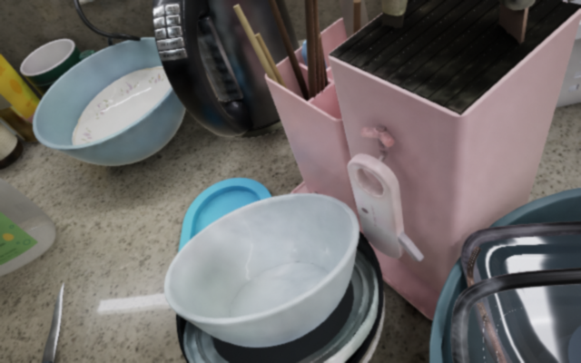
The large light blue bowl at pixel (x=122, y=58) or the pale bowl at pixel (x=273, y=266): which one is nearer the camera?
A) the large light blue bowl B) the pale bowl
B)
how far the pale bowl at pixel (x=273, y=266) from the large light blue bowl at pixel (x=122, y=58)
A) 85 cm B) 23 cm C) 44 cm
C)
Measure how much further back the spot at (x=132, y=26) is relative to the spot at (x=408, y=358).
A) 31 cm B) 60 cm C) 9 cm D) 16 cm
A)
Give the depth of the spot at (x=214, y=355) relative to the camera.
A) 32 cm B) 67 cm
A)
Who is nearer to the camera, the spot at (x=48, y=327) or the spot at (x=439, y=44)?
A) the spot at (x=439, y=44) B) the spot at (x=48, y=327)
A)
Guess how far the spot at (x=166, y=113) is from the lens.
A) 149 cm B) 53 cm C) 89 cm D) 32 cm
B)
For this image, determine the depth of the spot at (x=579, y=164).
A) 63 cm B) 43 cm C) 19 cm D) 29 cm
B)
